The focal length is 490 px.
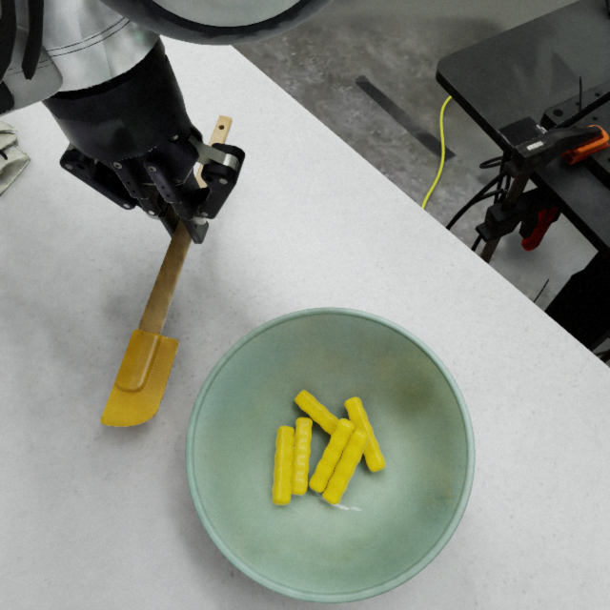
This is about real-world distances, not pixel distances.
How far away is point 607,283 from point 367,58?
154.2 centimetres

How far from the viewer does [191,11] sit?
13.0 cm

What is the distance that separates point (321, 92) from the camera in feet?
5.938

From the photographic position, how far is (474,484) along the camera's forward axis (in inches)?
13.61

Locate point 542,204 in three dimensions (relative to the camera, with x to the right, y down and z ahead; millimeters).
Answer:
(264, -111, 544)

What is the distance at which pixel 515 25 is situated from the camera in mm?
1874

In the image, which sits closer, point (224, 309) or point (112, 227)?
point (224, 309)

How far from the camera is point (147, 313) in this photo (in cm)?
37.5

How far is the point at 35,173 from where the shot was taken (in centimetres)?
52.7

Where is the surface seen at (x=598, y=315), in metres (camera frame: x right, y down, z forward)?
(0.401, 0.014, 0.671)

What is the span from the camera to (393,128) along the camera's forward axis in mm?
1696

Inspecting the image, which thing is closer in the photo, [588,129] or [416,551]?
[416,551]

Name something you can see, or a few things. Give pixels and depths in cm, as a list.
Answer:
- spatula (136, 365): 35.6 cm

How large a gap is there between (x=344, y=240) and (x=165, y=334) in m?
0.180

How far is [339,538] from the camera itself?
1.046ft

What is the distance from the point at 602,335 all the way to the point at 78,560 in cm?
68.0

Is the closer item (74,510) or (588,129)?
(74,510)

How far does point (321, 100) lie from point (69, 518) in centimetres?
170.7
